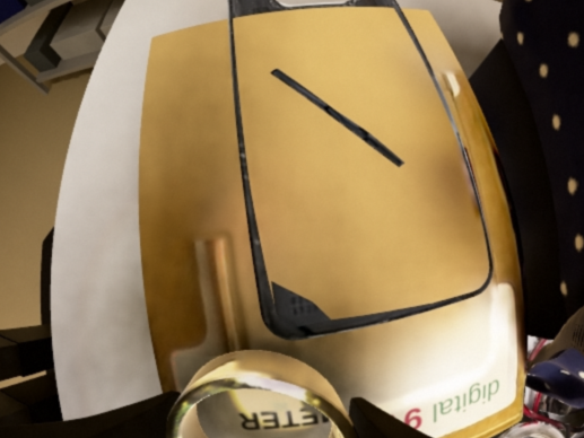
The white tape roll near (539, 432) is at a depth of 10.1 centimetres.
In camera coordinates, the cardboard box near (188, 141) has a depth of 9.4 centimetres.
In this image, the depth of the thin black strip near (388, 154) is roughly 9.1 centimetres.
The distance from the camera to the spot at pixel (271, 423) is 7.8 centimetres.
The camera is separated from the spot at pixel (439, 272) by 8.5 centimetres.
The thin black strip near (388, 154) and the spot at pixel (304, 426) are 9.2 centimetres apart.
In this photo, of the spot at pixel (304, 426) and the spot at pixel (120, 404), the more distant one is the spot at pixel (120, 404).
From the spot at pixel (130, 150) to the white tape roll near (539, 432) it is 30.9 centimetres.
